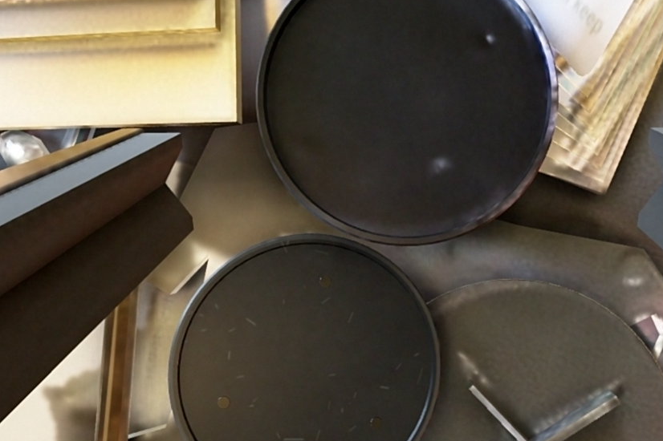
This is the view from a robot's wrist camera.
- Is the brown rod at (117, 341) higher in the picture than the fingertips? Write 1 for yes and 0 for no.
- 0.
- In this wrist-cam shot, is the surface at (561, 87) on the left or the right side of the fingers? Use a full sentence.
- Horizontally, the surface at (561, 87) is offset from the gripper to the right.
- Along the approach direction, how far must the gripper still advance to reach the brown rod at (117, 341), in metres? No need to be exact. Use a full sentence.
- The approach depth from the fingertips to the brown rod at (117, 341) is about 0.02 m.
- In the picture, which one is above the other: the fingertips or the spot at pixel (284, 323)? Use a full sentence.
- In the picture, the fingertips are above the spot at pixel (284, 323).
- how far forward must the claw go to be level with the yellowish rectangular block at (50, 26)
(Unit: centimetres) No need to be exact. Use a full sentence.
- In the gripper's forward direction, the gap from the tips to the yellowish rectangular block at (50, 26) measures 3 cm.
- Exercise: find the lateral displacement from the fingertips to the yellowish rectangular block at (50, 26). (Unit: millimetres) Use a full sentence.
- The horizontal offset in the image from the tool tip to the yellowish rectangular block at (50, 26) is 98 mm left.
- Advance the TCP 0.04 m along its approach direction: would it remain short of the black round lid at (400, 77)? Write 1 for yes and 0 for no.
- 0
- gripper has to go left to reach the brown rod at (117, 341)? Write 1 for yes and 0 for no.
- 1
